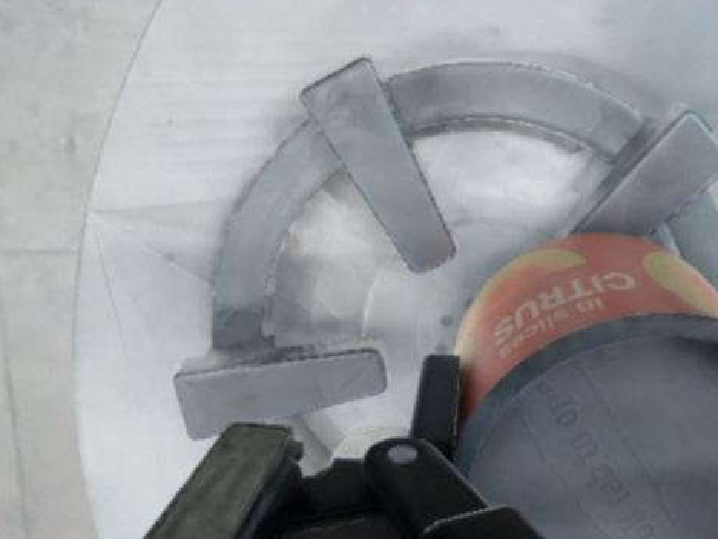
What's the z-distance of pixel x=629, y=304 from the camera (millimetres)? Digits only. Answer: 127
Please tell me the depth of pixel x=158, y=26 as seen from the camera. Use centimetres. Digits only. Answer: 19.6
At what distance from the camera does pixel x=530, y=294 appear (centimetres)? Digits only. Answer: 14.9
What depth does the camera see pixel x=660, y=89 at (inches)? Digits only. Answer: 7.6
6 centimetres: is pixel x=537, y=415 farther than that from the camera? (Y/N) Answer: Y
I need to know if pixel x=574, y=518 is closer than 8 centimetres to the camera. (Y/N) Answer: N
